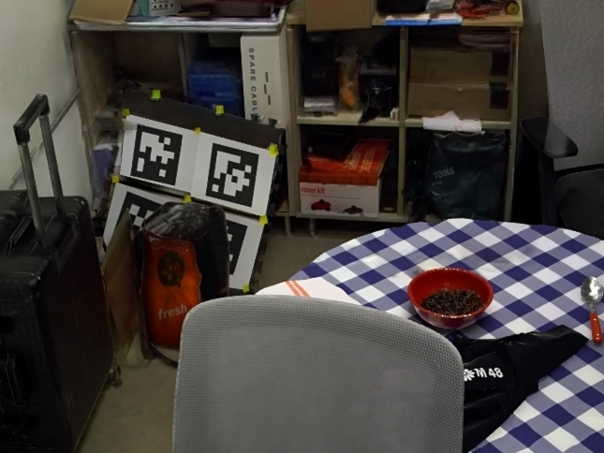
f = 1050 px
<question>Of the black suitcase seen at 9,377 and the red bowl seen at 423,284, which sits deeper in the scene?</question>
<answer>black suitcase</answer>
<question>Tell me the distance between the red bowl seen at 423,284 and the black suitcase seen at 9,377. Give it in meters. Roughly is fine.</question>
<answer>1.1</answer>
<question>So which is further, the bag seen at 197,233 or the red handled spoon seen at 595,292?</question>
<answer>bag</answer>
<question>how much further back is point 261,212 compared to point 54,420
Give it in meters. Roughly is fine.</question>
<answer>0.7</answer>
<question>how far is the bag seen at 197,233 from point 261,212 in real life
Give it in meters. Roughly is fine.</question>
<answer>0.3</answer>
